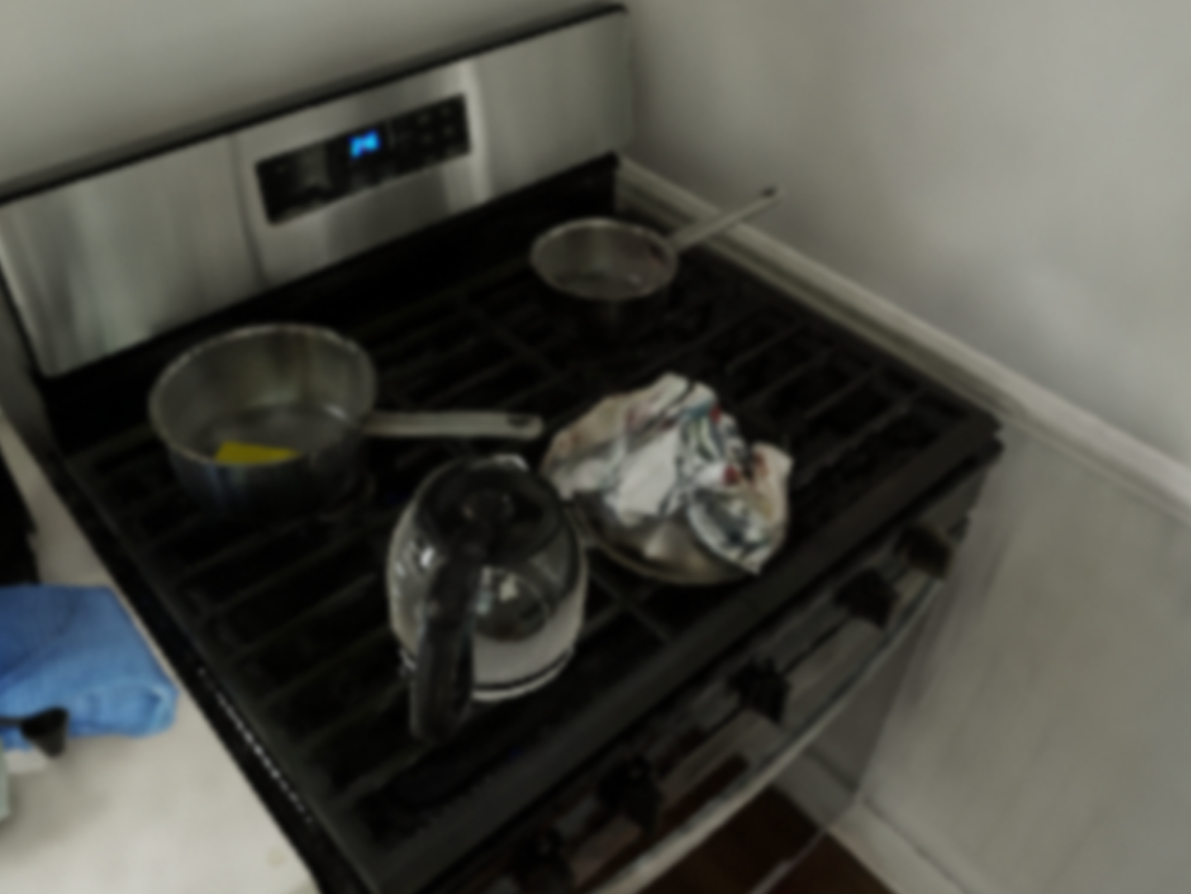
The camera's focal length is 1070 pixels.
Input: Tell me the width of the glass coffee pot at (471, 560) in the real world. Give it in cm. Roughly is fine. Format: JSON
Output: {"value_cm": 15}
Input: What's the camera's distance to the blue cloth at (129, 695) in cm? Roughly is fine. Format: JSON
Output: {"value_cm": 85}
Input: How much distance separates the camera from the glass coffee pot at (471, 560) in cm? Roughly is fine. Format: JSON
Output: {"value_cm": 73}
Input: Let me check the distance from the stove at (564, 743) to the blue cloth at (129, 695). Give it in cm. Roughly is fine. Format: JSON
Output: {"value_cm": 35}
